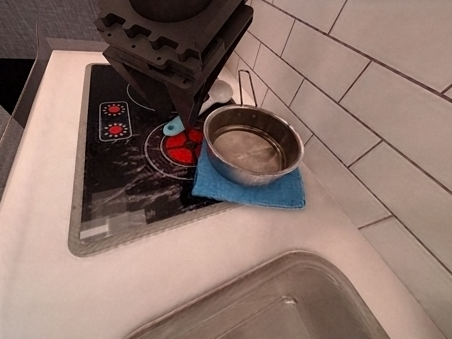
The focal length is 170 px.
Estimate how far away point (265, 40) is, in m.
0.222
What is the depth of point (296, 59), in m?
0.186
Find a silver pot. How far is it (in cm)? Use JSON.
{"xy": [264, 157], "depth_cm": 18.3}
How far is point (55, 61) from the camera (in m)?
0.239
